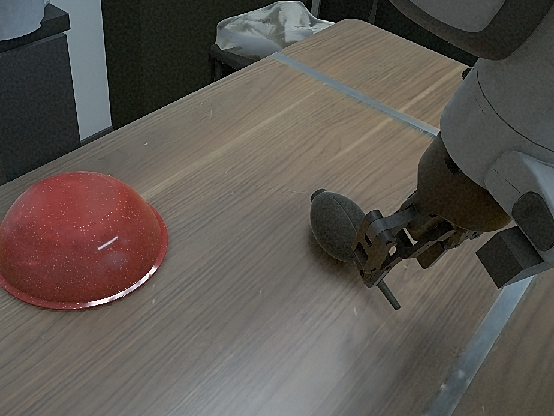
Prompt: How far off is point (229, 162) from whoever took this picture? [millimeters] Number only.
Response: 679

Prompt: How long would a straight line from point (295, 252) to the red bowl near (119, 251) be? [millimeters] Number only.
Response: 174

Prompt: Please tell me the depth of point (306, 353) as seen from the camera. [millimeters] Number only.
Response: 497

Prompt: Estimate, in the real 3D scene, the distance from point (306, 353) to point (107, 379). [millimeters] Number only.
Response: 163

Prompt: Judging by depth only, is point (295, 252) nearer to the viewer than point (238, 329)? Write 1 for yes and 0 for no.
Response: 0

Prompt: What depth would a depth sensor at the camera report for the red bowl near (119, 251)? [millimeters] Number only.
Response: 509

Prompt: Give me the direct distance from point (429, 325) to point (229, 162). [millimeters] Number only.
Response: 290

